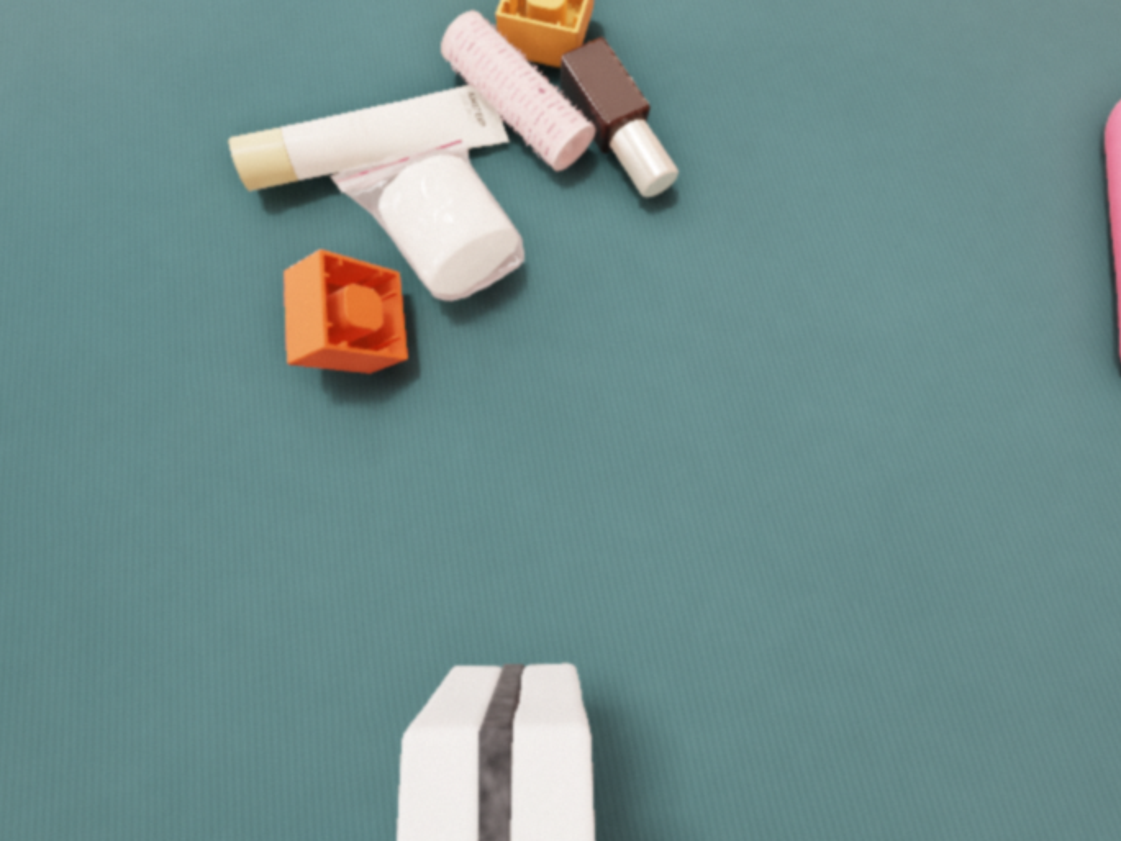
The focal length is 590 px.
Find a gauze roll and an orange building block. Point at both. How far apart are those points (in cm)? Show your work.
Gauze roll: at (466, 230), depth ≈ 18.3 cm
Orange building block: at (343, 333), depth ≈ 18.8 cm
Gap in the image plane ≈ 5.1 cm
Depth gap = 18.8 - 18.3 = 0.5 cm
Straight-line distance = √(gap in the image plane² + depth gap²) = √(5.1² + 0.5²) = 5.1 cm
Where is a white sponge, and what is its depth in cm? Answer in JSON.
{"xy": [530, 761], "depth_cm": 7.8}
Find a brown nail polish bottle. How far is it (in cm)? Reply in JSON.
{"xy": [602, 100], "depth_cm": 21.7}
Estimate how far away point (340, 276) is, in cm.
19.8
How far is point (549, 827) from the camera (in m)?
0.07
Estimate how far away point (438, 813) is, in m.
0.08
